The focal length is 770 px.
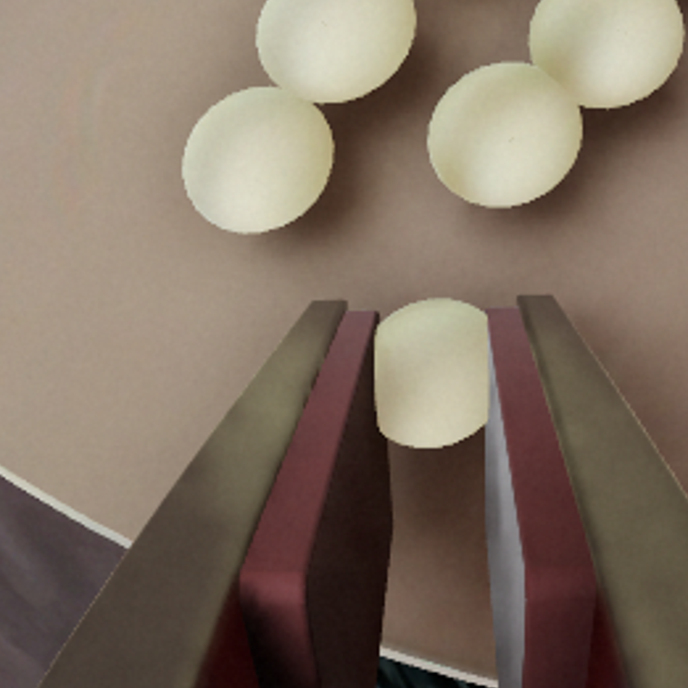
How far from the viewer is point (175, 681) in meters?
0.025

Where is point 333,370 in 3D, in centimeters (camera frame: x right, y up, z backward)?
(-0.1, -0.2, -5.6)

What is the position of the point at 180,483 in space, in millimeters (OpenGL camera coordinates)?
(-9, -7, -40)

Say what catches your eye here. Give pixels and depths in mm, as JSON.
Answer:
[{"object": "cream rounded ball", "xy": [428, 357], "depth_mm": 62}]

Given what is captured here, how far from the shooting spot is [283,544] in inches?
1.36

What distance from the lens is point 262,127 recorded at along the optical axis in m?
0.064

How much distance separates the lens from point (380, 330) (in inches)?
2.58

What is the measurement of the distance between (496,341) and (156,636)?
0.126ft

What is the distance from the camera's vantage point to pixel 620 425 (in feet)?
0.137

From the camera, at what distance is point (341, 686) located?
0.128 feet

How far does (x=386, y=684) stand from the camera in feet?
1.333

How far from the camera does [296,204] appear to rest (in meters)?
0.068
